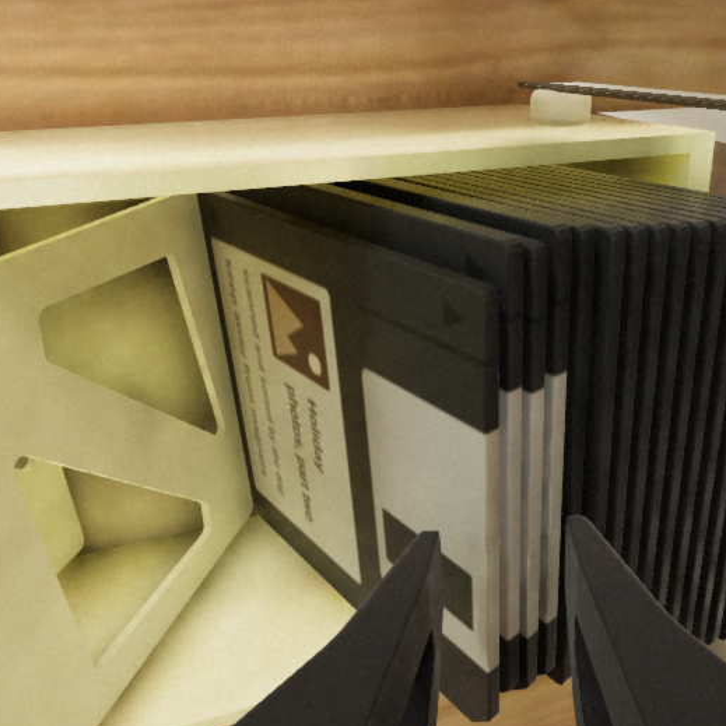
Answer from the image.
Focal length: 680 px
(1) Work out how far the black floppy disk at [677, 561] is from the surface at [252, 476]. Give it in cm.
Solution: 11.7
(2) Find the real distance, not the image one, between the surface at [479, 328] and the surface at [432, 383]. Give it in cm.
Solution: 1.7
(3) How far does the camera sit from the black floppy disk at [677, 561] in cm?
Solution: 12.0
